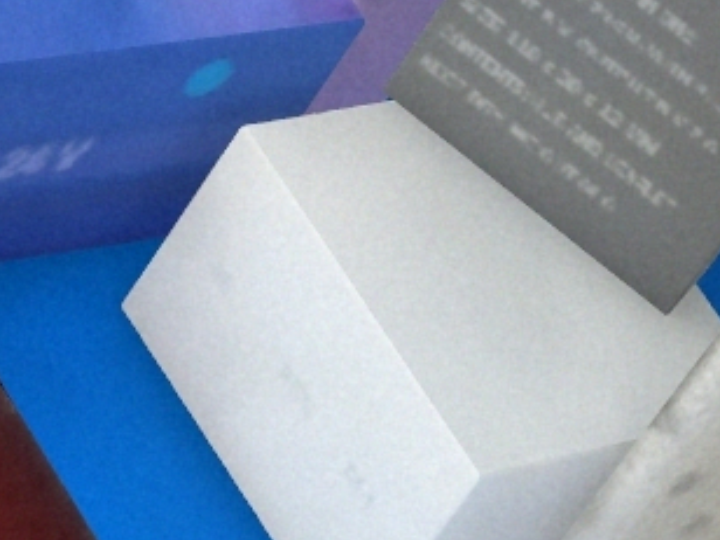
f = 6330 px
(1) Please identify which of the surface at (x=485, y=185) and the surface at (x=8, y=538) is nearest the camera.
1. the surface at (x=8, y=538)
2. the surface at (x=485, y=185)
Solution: 1. the surface at (x=8, y=538)
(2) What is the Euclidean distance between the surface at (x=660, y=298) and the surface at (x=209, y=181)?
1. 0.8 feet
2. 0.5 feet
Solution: 2. 0.5 feet
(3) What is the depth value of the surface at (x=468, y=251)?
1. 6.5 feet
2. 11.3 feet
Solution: 1. 6.5 feet
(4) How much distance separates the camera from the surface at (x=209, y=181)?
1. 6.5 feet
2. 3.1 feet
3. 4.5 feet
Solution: 1. 6.5 feet
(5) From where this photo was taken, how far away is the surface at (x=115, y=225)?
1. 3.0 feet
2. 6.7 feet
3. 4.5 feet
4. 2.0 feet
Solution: 2. 6.7 feet
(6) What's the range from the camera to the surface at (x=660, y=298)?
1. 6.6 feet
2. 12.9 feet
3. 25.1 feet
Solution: 1. 6.6 feet
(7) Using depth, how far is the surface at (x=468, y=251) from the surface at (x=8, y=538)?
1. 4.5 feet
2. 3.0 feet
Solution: 2. 3.0 feet
